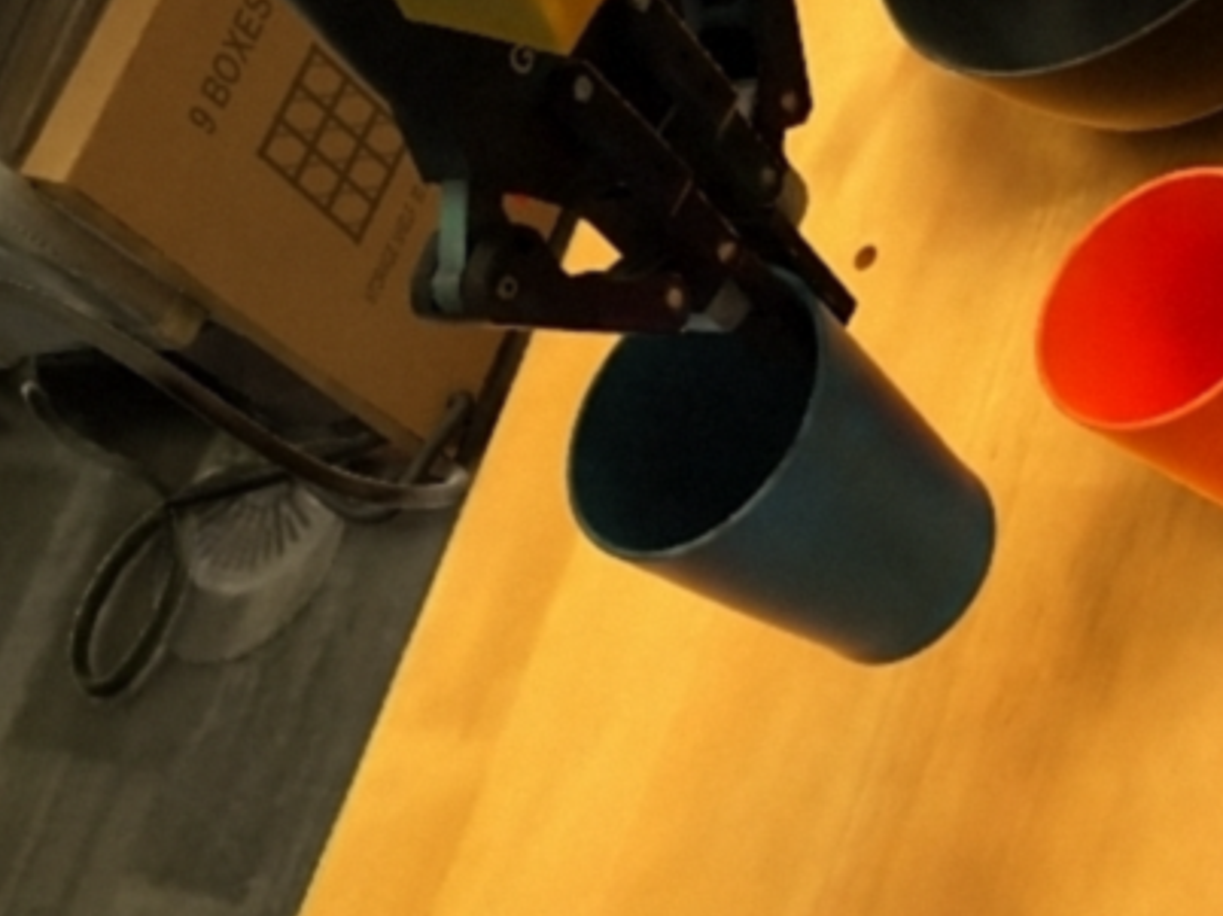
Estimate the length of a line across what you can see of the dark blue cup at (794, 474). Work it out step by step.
Actual span ~ 6.9 cm
Opposite edges: (673, 583), (894, 386)
Apparent span = sqrt((894 - 673)**2 + (583 - 386)**2) = 296 px
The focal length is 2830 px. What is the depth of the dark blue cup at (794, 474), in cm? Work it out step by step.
Depth = focal length * actual span / apparent span = 2830 * 6.9 / 296 = 66.0 cm
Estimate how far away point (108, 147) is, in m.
2.04
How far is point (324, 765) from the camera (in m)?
2.24
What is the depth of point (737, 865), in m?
0.86
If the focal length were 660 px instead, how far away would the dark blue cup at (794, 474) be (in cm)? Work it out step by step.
Depth = focal length * actual span / apparent span = 660 * 6.9 / 296 = 15.4 cm
